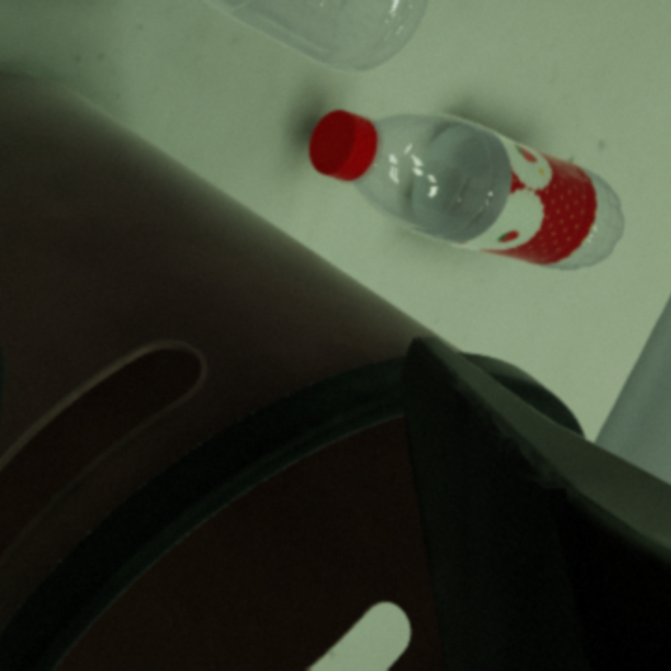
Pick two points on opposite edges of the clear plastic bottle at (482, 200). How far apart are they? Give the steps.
True size ~ 6.1 cm
Edge pixels: (465, 247), (506, 138)
Apparent size = sqrt((506 - 465)**2 + (247 - 138)**2) = 116 px
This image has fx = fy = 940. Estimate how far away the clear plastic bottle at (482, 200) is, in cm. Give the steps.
Distance from the camera = focal length * true size / apparent size = 940 * 6.1 / 116 = 49.4 cm
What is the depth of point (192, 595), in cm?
37.3
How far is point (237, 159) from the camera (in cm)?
46.9
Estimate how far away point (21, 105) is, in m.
0.34
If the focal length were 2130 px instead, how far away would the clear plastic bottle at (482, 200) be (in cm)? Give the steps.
Distance from the camera = focal length * true size / apparent size = 2130 * 6.1 / 116 = 112.0 cm
